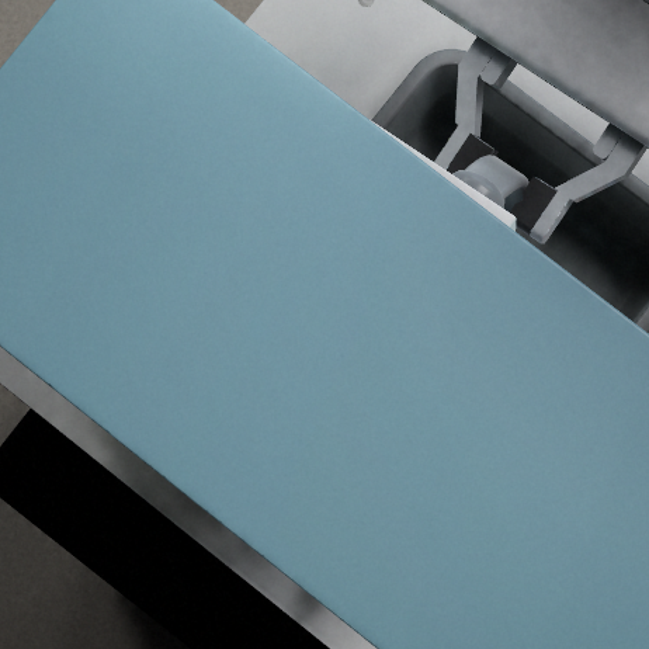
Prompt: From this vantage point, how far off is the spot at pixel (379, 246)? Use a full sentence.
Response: Relative to the camera, the spot at pixel (379, 246) sits at a depth of 807 mm.

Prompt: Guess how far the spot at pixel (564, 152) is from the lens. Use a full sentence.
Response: From the viewpoint of this photo, the spot at pixel (564, 152) is 1218 mm away.

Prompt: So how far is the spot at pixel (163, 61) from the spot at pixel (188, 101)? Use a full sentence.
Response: A string stretched from the spot at pixel (163, 61) to the spot at pixel (188, 101) would measure 16 mm.

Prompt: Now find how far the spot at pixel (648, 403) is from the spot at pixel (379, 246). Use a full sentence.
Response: Taking depth into account, the spot at pixel (379, 246) and the spot at pixel (648, 403) are 96 mm apart.

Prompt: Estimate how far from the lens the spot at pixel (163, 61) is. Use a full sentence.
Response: In this image, the depth of the spot at pixel (163, 61) is roughly 820 mm.

